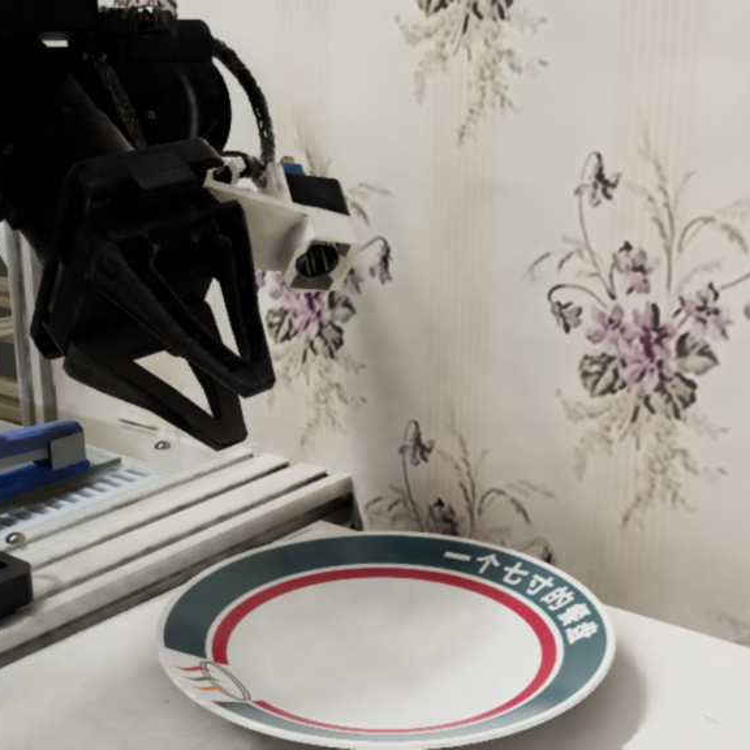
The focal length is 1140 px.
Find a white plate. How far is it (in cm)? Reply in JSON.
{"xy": [300, 617], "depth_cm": 49.5}
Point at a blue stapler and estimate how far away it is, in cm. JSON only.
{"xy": [59, 443], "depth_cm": 66.5}
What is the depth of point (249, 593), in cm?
50.5
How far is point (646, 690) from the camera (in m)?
0.440
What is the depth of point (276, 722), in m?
0.396
